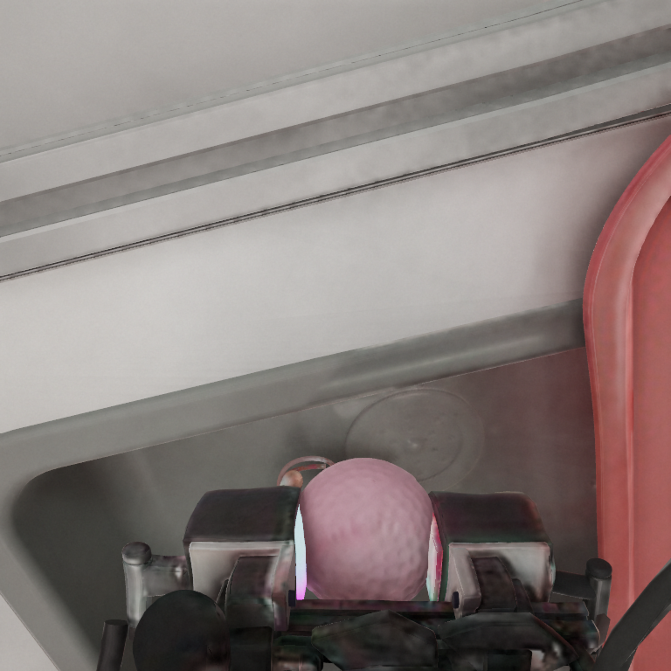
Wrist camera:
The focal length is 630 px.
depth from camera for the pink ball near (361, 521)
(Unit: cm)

15.7 cm

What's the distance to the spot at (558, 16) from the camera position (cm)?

13.6 cm

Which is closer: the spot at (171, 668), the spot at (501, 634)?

the spot at (171, 668)

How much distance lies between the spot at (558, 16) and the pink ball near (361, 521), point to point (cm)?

12.5 cm

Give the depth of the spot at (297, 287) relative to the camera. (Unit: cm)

17.2 cm

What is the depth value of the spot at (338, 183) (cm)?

15.0 cm

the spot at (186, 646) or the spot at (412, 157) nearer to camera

the spot at (186, 646)

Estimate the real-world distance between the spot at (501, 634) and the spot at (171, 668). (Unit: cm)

6.7 cm

